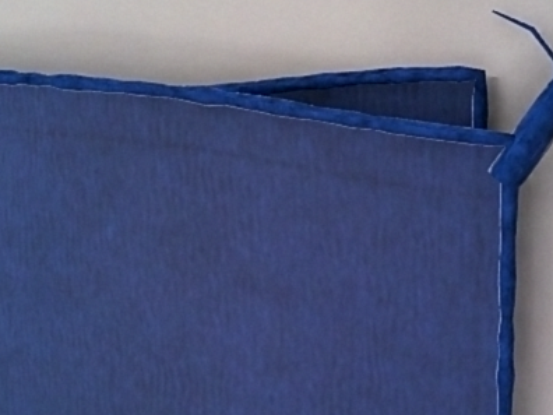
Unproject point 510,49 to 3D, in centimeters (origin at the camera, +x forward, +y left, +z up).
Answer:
(17.2, -3.4, 2.3)

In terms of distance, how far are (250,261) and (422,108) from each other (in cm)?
3.7

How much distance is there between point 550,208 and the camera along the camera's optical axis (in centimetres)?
17.5

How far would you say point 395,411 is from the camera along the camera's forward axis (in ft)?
0.605

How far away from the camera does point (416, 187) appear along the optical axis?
0.174 meters

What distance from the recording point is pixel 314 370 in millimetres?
188

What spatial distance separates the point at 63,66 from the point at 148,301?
4.3cm

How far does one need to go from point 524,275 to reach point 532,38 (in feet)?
0.119

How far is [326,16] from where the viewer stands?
0.182m

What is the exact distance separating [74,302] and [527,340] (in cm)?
7.7

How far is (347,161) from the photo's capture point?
177 millimetres

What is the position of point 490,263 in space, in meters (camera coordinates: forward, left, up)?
(0.173, -0.032, -0.008)

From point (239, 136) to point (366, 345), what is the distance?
3.8cm

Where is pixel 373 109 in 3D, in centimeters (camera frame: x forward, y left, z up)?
(18.1, -1.5, 1.5)

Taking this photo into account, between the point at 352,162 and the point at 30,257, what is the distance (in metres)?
0.064

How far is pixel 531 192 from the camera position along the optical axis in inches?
6.93

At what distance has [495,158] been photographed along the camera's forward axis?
6.62 inches

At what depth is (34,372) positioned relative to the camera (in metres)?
0.212
